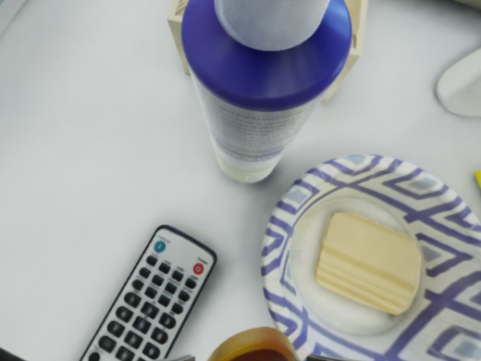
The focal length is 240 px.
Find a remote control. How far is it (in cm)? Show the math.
Location: (153, 310)
Opposite edges: (117, 294), (180, 331)
Size in the image = √((180 - 117)² + (331 - 294)²) = 73 px
True size ≈ 4.9 cm
Depth = focal length · true size / size in the image = 240 · 4.9 / 73 = 16.1 cm
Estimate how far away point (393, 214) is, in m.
0.187
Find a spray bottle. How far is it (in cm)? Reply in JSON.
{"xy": [247, 143], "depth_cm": 9.6}
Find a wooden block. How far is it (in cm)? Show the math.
Location: (386, 259)
Opposite edges: (321, 244), (418, 281)
Size in the image = √((418 - 321)² + (281 - 244)²) = 104 px
True size ≈ 7.2 cm
Depth = focal length · true size / size in the image = 240 · 7.2 / 104 = 16.6 cm
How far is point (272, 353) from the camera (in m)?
0.076
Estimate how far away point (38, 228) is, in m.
0.188
